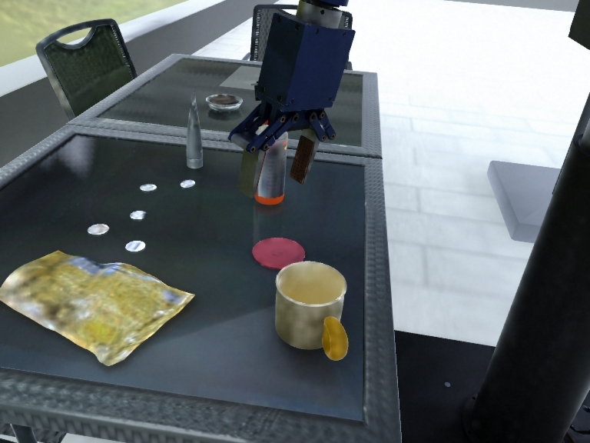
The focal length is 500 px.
Find the difference in distance from the camera, the chair at (85, 61) versus the small dish at (233, 101).
Around 22.0 cm.
Which is the more faraway one, the grey tube at (193, 131) or the beige mug at (312, 310)?
The grey tube.
Work out how far point (129, 304) is from the camera's viewpoint.
Around 69.2 cm.
By how much does the camera's distance to point (99, 95) exceed its distance to the red round coaster at (274, 254)?
Around 88.9 cm.
Tell me: point (447, 431) or the yellow snack packet at (139, 303), which is nearer the camera?
The yellow snack packet at (139, 303).
Tell me which of point (47, 41) and point (458, 366) is more distant from the lens.
Point (47, 41).
